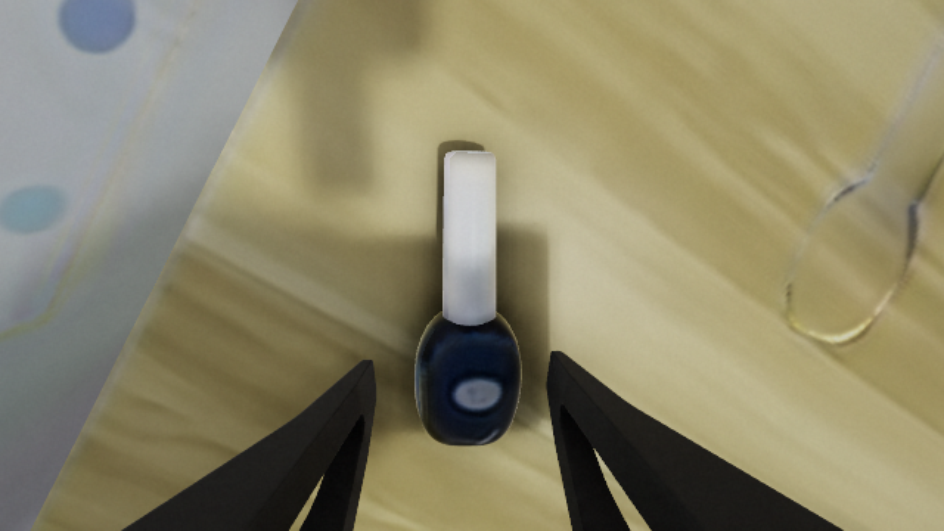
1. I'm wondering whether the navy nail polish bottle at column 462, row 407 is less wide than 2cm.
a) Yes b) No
b)
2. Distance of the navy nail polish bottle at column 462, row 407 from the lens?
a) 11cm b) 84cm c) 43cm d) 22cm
a)
